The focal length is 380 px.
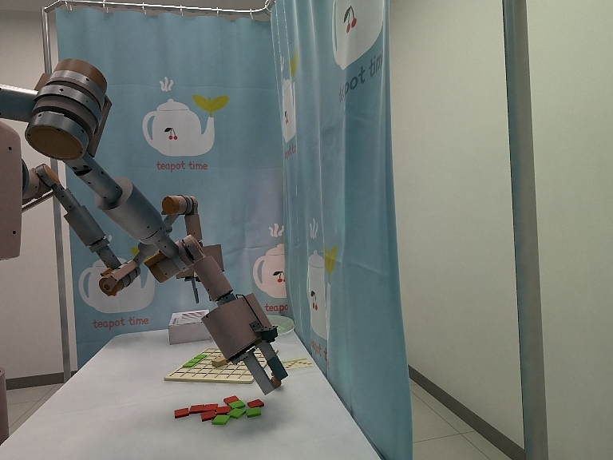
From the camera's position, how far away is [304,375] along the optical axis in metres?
0.879

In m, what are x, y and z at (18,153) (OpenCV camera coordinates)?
(-0.662, -0.175, 0.876)

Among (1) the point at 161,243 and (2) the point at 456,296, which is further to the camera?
(2) the point at 456,296

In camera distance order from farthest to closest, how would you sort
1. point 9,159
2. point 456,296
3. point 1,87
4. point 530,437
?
point 456,296
point 9,159
point 1,87
point 530,437

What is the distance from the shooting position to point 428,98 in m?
2.208

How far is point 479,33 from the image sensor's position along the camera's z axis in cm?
175.1

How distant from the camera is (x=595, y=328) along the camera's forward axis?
1.276 metres

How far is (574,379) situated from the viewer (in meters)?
1.365

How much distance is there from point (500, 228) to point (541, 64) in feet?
2.188

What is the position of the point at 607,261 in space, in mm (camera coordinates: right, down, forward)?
(966, 101, 1220)

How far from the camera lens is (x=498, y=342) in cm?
174.3

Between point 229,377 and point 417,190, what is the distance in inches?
72.45

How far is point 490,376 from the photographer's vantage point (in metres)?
1.811

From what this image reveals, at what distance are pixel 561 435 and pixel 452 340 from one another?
705 millimetres

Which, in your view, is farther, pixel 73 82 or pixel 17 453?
pixel 17 453

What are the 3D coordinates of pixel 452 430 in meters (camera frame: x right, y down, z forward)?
(0.750, 1.024, 1.949)

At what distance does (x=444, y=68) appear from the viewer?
2029 millimetres

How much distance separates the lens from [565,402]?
1407 mm

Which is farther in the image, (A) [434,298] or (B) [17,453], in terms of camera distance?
(A) [434,298]

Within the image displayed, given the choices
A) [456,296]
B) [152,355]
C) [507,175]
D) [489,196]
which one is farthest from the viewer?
[456,296]

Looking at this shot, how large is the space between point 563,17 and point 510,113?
1302 millimetres

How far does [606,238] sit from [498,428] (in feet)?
3.473

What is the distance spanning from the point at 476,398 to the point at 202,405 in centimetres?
167.1
